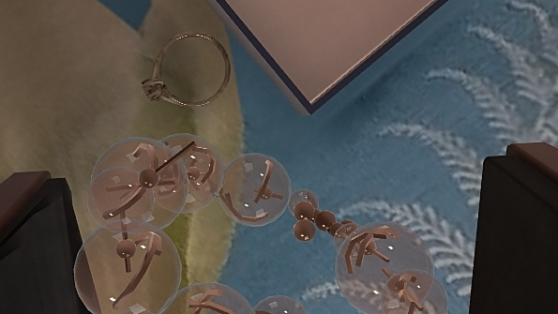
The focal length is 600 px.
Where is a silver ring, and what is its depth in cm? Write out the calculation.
Location: (154, 86)
Endpoints: (172, 102), (213, 37)
Apparent size = √((213 - 172)² + (102 - 37)²) = 77 px
Real size ≈ 2.1 cm
Depth = focal length · real size / apparent size = 600 · 2.1 / 77 = 16.4 cm
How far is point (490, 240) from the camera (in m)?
0.066
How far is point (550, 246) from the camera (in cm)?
5.2
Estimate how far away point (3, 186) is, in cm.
6.4
